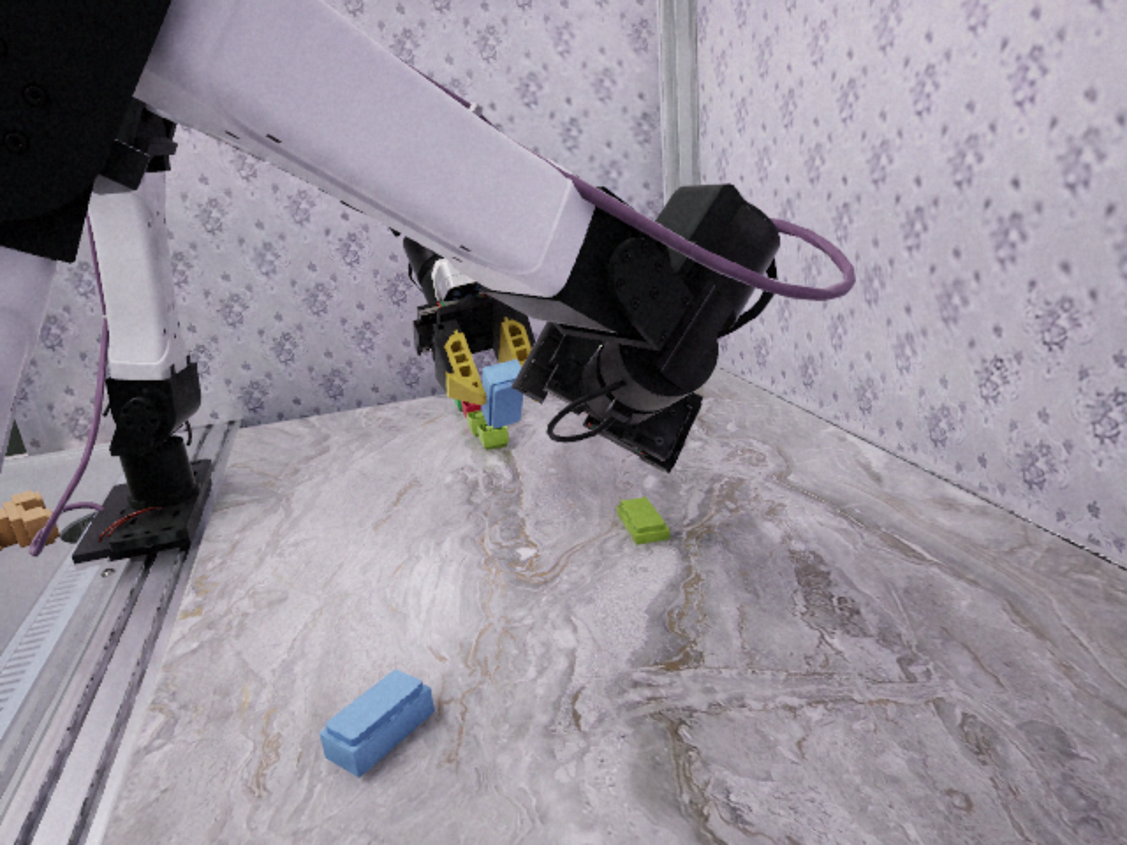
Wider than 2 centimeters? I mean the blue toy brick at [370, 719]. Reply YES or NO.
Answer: YES
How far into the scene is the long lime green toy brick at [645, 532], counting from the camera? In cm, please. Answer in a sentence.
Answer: The photo places the long lime green toy brick at [645, 532] at a depth of 66.5 centimeters.
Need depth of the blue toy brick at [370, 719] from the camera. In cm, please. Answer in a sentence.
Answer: From where the picture was taken, the blue toy brick at [370, 719] is about 44.9 centimeters away.
